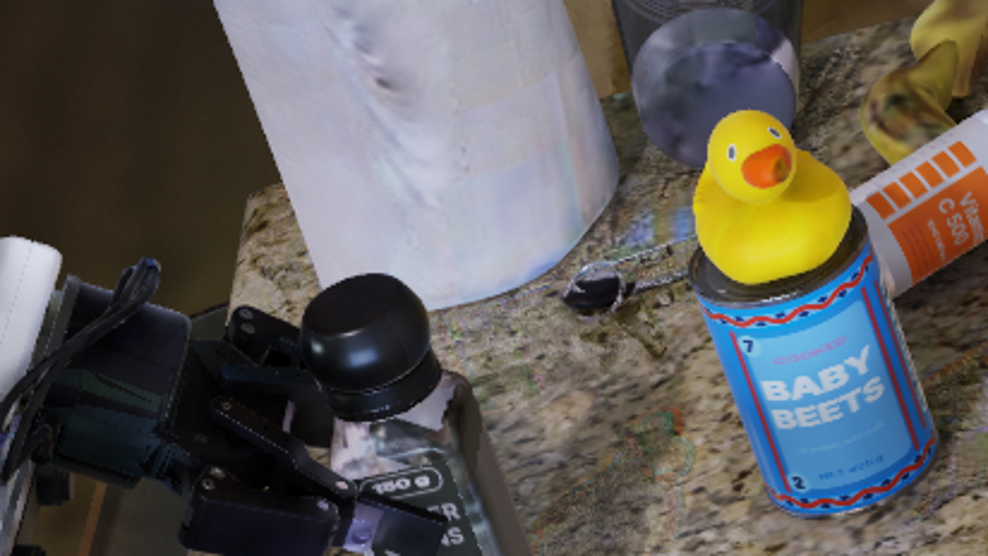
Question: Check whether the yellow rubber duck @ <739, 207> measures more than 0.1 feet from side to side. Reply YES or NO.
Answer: YES

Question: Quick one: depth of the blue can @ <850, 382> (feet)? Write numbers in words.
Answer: seven feet

